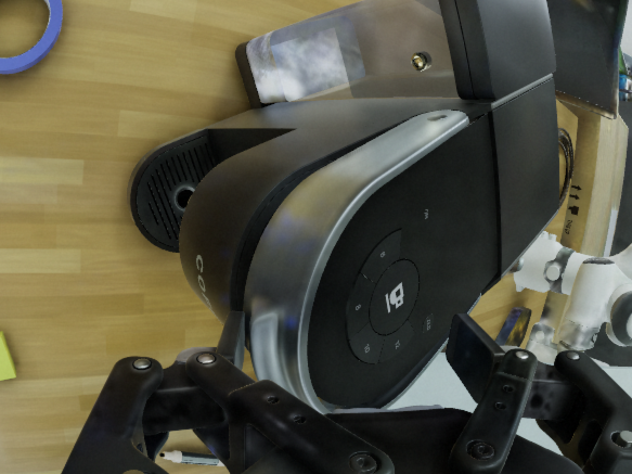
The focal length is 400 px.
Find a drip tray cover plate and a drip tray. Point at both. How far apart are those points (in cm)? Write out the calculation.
Drip tray cover plate: at (144, 194), depth: about 37.4 cm
Drip tray: at (160, 149), depth: about 37.5 cm
Gap in the image plane: about 4.8 cm
Depth gap = 37.5 - 37.4 = 0.1 cm
Straight-line distance = sqrt(gap in the image plane^2 + depth gap^2) = sqrt(4.8^2 + 0.1^2) = 4.8 cm
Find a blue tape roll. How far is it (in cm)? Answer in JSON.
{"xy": [30, 55], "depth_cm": 29.5}
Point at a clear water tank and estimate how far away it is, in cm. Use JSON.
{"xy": [394, 25], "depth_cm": 22.5}
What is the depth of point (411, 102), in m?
0.241
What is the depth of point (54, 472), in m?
0.400
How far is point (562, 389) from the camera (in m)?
0.096
